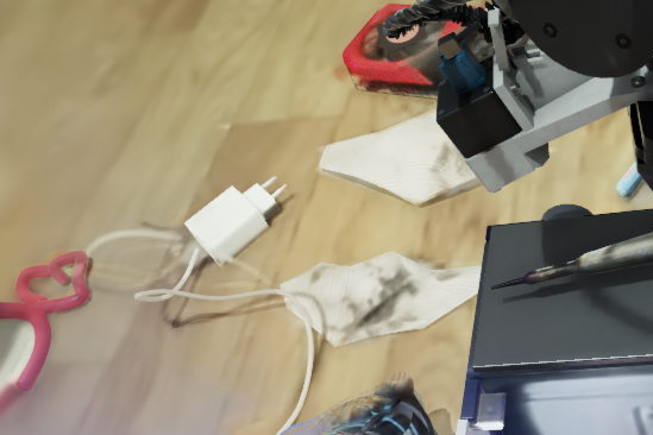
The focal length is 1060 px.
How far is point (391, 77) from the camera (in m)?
1.01
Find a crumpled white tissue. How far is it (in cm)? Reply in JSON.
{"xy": [328, 302], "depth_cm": 85.0}
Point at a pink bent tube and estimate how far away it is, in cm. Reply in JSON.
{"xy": [38, 304], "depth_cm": 94.4}
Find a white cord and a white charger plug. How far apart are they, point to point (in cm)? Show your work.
White cord: at (170, 294), depth ≈ 85.1 cm
White charger plug: at (224, 224), depth ≈ 92.6 cm
Offset in the image plane ≈ 6.1 cm
Depth offset = 92.6 - 85.1 = 7.5 cm
Straight-line distance = √(offset in the image plane² + depth offset²) = √(6.1² + 7.5²) = 9.7 cm
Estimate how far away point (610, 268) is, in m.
0.50
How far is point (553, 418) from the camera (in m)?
0.52
